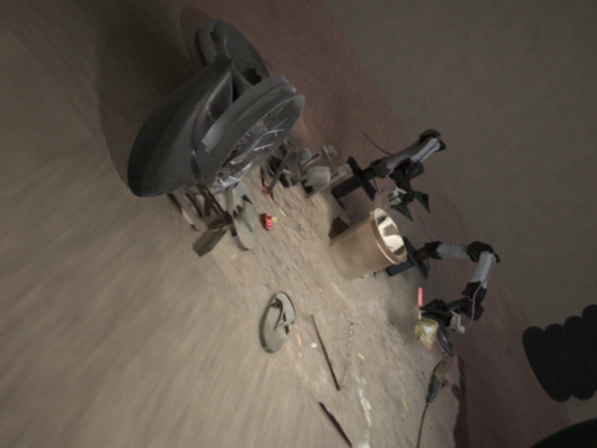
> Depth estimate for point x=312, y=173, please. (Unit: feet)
8.6 feet.
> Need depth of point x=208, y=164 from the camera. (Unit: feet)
6.3 feet.
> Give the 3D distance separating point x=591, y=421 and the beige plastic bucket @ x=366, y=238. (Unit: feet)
4.1 feet.
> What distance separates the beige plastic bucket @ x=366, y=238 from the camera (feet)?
8.4 feet.
